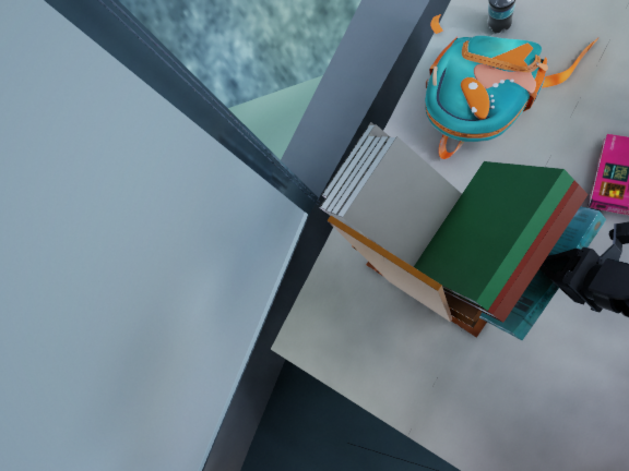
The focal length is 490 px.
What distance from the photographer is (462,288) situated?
74.7 cm

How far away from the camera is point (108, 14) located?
70.7 centimetres

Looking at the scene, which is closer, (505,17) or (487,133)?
(487,133)

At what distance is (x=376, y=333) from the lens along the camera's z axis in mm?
1194

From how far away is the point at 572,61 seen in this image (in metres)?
1.194

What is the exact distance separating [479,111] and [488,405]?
2.139 feet

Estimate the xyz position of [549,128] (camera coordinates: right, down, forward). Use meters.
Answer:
(0.556, -0.255, 1.177)

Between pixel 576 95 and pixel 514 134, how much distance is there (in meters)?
0.161

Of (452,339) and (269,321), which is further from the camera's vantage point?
(269,321)

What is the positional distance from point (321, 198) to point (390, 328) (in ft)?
2.216

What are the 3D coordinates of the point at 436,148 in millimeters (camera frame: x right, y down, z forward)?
(307, -219, 1245)

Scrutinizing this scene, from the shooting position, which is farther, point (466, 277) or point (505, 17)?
point (505, 17)

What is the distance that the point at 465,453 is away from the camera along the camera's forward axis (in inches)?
42.82

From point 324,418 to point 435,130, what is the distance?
1.226 meters

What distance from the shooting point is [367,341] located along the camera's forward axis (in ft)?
3.924

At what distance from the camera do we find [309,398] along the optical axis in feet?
6.435

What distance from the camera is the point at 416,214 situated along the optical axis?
2.771 feet
